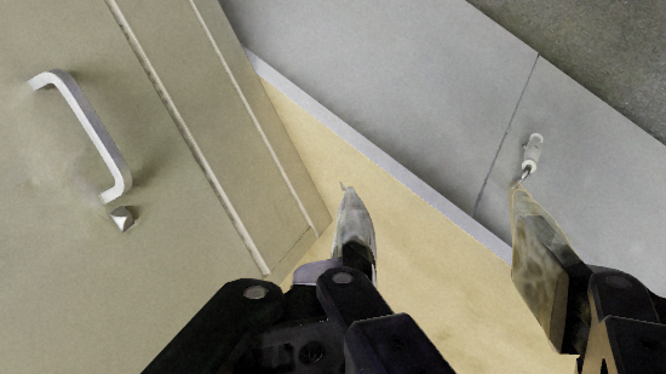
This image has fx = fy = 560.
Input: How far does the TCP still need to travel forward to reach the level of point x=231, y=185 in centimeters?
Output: 28.6 cm more.
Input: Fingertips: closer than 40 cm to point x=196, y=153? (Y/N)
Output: Y
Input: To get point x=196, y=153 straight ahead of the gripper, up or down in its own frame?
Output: Go down.
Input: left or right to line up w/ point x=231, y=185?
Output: The answer is left.
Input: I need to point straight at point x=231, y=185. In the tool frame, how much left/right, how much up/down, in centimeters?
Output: It's 11.9 cm left and 9.7 cm down.
